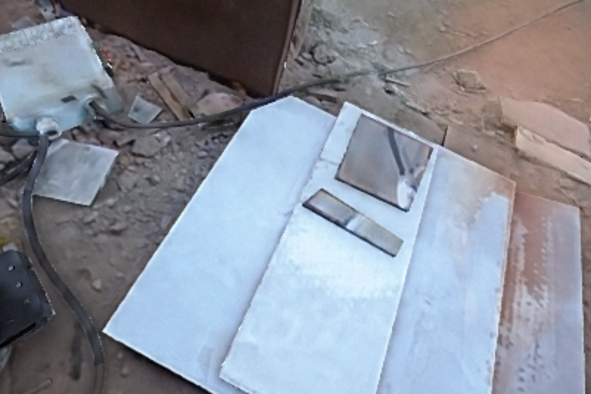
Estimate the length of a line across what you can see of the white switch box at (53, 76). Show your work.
Physical size ~ 16.4 cm
Endpoints: (36, 25), (71, 128)
Size in the image = sqrt((71 - 36)**2 + (128 - 25)**2) = 109 px
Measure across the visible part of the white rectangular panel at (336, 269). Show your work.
Physical size ~ 16.1 cm
Endpoints: (278, 243), (399, 298)
Size in the image = sqrt((399 - 278)**2 + (298 - 243)**2) = 133 px
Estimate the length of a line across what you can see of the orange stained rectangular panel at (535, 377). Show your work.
Physical size ~ 11.0 cm
Endpoints: (493, 378), (584, 376)
Size in the image = sqrt((584 - 493)**2 + (378 - 376)**2) = 91 px
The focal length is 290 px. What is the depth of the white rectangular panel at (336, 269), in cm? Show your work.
Distance = focal length * physical size / size in the image = 290 * 16.1 / 133 = 35.1 cm
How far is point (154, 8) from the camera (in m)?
0.449
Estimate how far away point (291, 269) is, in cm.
35.6
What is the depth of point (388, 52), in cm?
78.7
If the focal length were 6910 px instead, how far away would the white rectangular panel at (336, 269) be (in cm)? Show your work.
Distance = focal length * physical size / size in the image = 6910 * 16.1 / 133 = 836.5 cm
